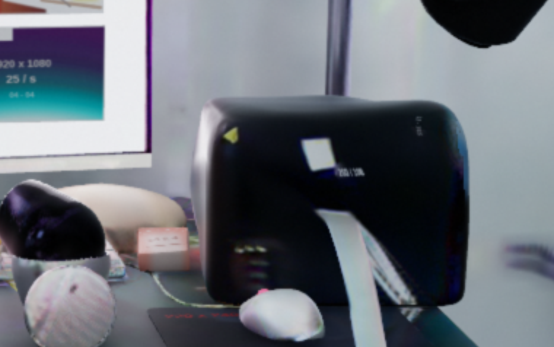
Of the spot at column 117, row 156 and the white computer mouse at column 289, row 306, which has the smaller depth? white computer mouse at column 289, row 306
How far off is the spot at column 82, row 219 from whoever took this picture (cm)? 165
Distance from camera to the black rounded case at column 366, row 177: does it exceed 310 cm? Write 1 for yes and 0 for no. 0
Judging from the image, how far is the spot at column 6, row 158 from the white computer mouse at column 289, row 306 (cm)? 48
How much distance lies between the spot at column 330, row 118 and the spot at column 117, row 156, point to point (cm)? 35
Estimate depth: the spot at column 330, row 118. (in cm) 176
